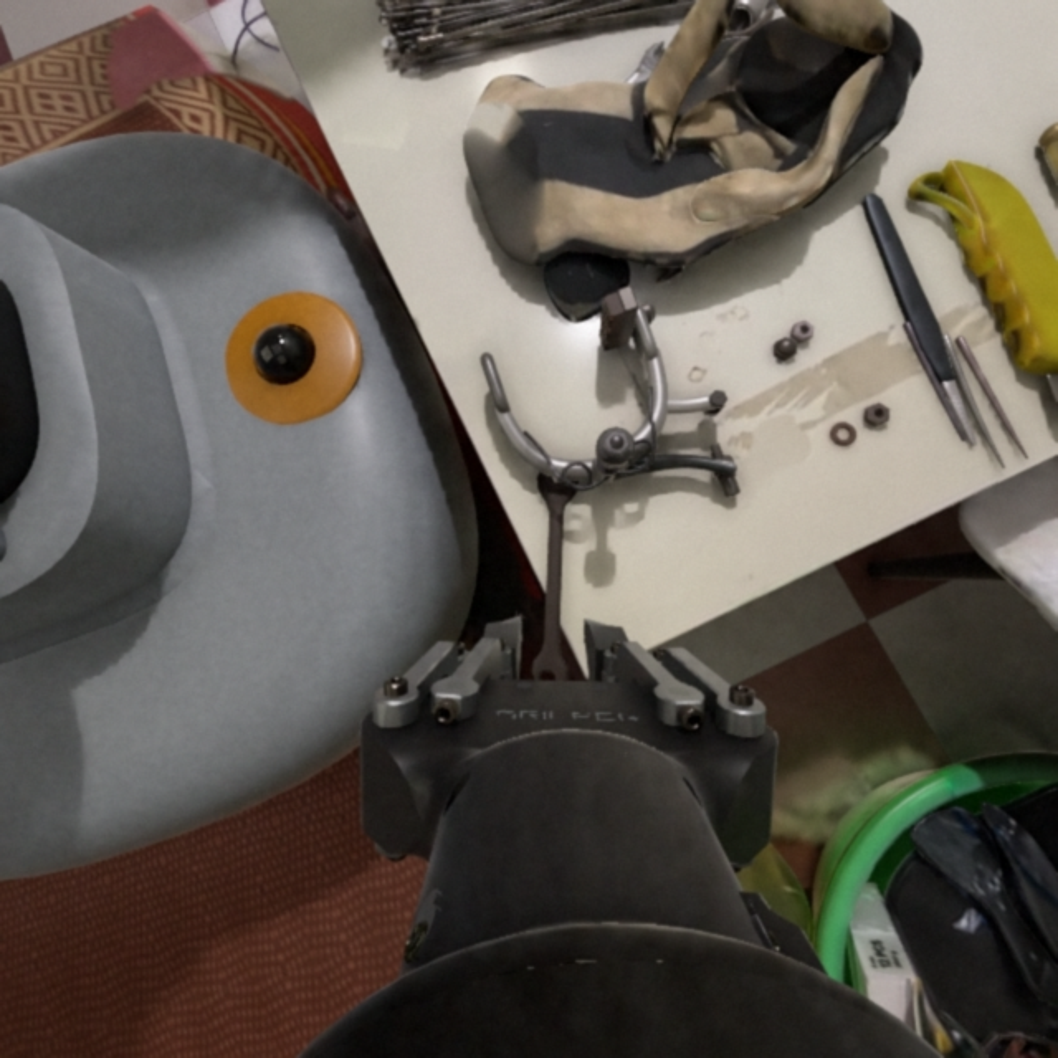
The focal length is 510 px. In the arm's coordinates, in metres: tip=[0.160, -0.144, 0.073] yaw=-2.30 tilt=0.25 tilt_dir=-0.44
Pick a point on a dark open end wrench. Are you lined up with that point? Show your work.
Dark open end wrench: at (556, 541)
Going straight down, the gripper lands at: (553, 620)
Error right in the picture ≈ 0.001 m
Error up in the picture ≈ 0.041 m
Picture right, in the arm's axes = (cos(yaw), sin(yaw)) = (cos(-2.30), sin(-2.30)) = (-0.666, -0.746)
Picture up, in the arm's axes = (-sin(yaw), cos(yaw)) = (0.746, -0.666)
Move = error right · picture right + error up · picture up = 0.001 · (-0.666, -0.746) + 0.041 · (0.746, -0.666) = (0.030, -0.028) m
Target = tip + move = (0.160, -0.144) + (0.030, -0.028) = (0.190, -0.172) m
Distance to move = √(0.030² + (-0.028)²) = 0.041 m
Lined up (within 0.02 m)? 0.041 ≥ 0.02, so no
